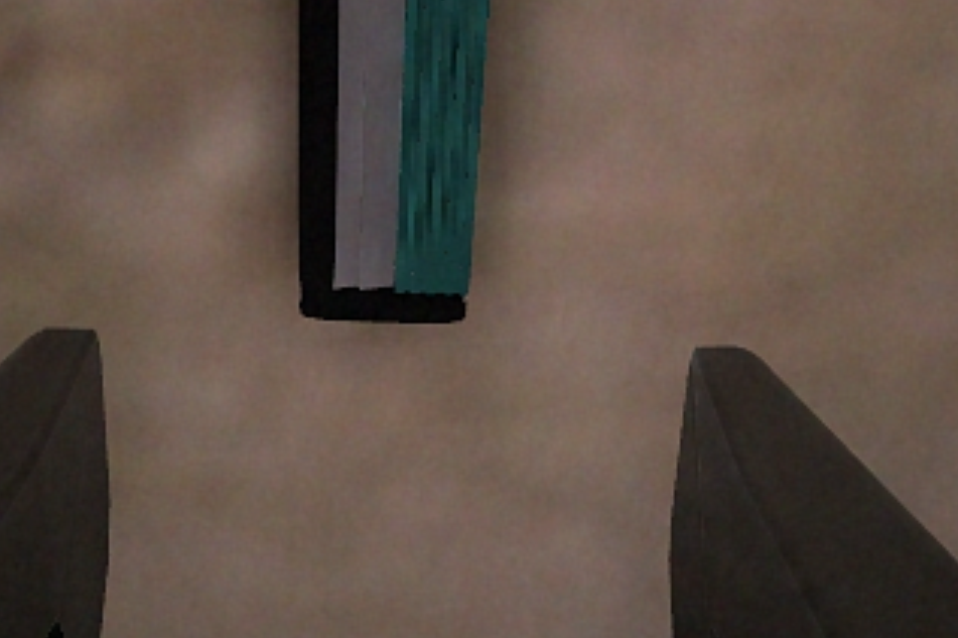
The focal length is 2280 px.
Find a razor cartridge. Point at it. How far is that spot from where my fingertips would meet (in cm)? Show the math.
Where the fingertips would meet: pixel (393, 431), depth ≈ 11.7 cm
Razor cartridge: pixel (403, 261), depth ≈ 14.5 cm
Ahead = object depth − fingertip depth = 14.5 − 11.7 = 2.8 cm
Right of the fingertips ≈ 0.0 cm
Down from the fingertips ≈ -0.7 cm
Distance = √(ahead² + right² + down²) = √(2.8² + 0.0² + (-0.7)²) = 2.9 cm
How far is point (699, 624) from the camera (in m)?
0.108
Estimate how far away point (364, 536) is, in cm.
17.0
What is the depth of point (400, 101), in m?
0.137
